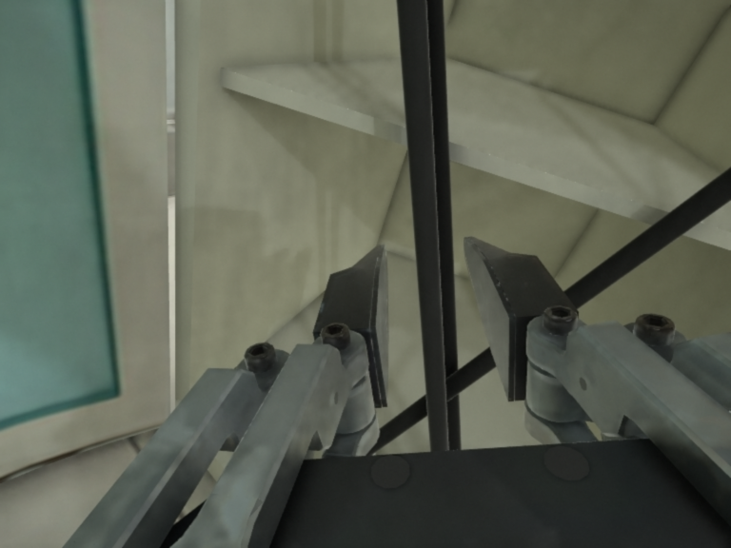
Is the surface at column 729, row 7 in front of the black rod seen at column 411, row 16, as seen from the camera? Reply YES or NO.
NO

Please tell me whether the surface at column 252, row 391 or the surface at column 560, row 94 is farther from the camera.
The surface at column 560, row 94

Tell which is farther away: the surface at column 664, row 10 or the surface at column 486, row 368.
The surface at column 664, row 10

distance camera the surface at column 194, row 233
0.237 m

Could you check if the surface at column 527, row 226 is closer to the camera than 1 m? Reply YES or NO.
YES

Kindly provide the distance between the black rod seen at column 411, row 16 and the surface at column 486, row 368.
0.166 m

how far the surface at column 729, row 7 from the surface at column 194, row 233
0.484 m

